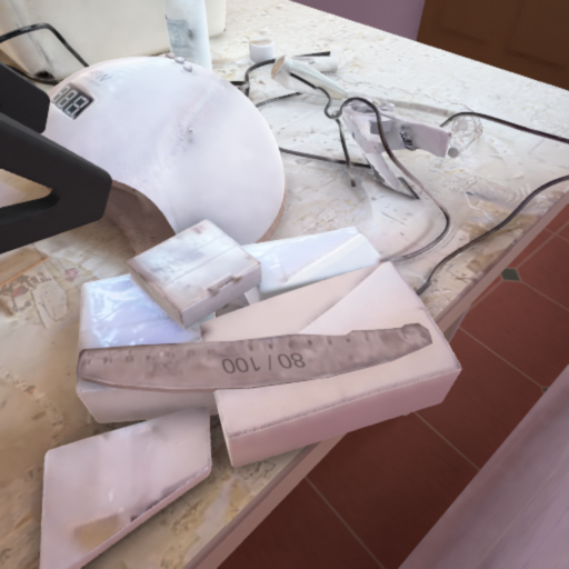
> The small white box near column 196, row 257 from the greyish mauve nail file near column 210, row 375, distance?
2.7 inches
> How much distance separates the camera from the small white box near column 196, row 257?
9.2 inches
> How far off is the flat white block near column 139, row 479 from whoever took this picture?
7.5 inches
